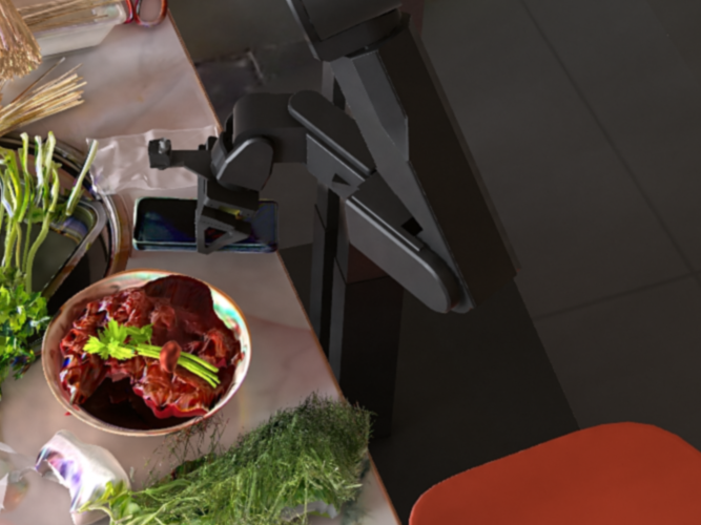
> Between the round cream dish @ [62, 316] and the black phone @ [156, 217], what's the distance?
around 0.19 metres
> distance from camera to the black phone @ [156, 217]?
around 2.79 metres
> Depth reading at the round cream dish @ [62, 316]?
around 2.67 metres
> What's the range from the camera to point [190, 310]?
around 2.70 metres
